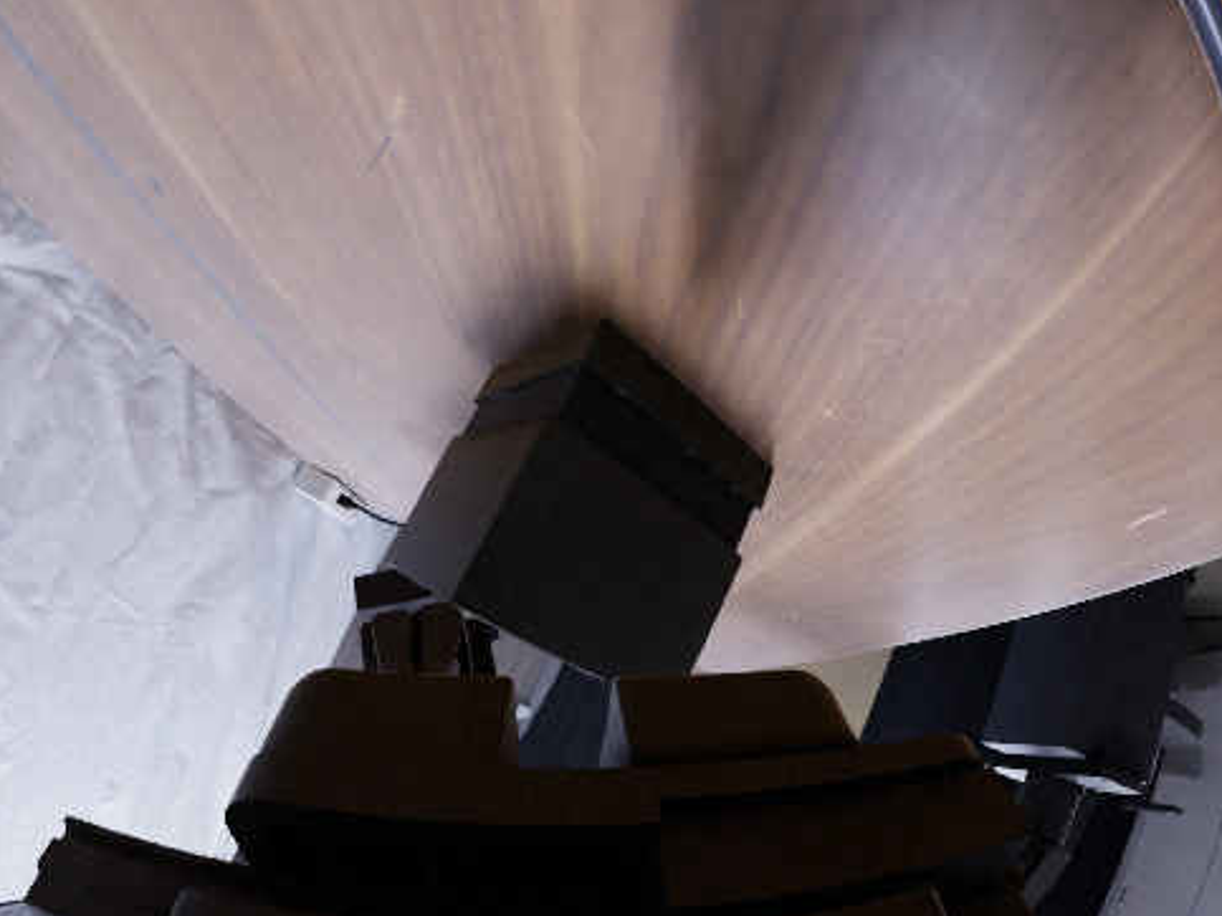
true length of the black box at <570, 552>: 4.6 inches
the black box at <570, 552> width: 2.3 inches
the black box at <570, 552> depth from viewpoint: 6.7 inches
